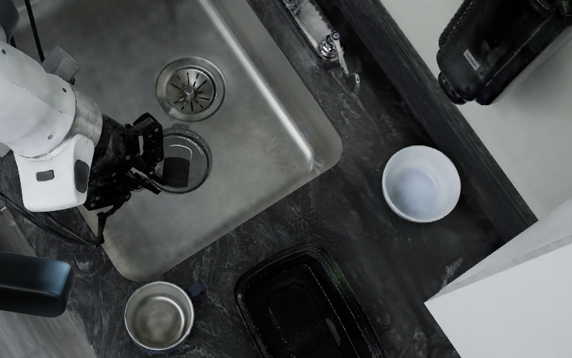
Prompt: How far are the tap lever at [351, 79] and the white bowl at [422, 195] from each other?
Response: around 0.21 meters

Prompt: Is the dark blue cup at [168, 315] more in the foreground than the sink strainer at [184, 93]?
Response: yes

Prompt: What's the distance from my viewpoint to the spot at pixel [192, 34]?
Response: around 1.45 meters

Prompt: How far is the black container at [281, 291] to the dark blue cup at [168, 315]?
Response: around 0.17 meters

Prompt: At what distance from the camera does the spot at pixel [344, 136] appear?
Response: around 1.28 meters

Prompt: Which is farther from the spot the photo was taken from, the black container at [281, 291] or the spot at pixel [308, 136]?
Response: the spot at pixel [308, 136]

